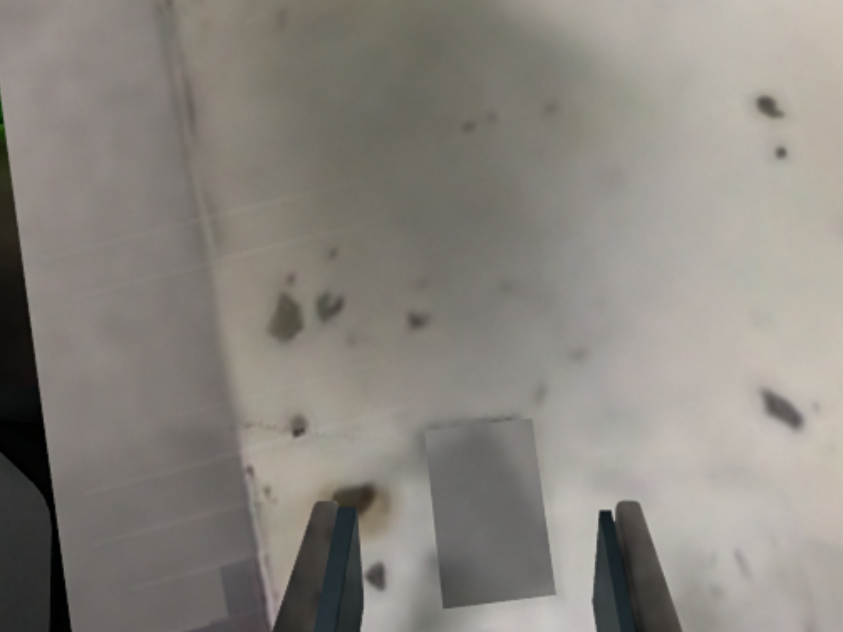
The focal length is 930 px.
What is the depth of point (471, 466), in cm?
17.8
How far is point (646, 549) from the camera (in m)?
0.139
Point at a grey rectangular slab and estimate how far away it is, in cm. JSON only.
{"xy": [485, 466], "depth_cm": 17.8}
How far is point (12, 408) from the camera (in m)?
0.827
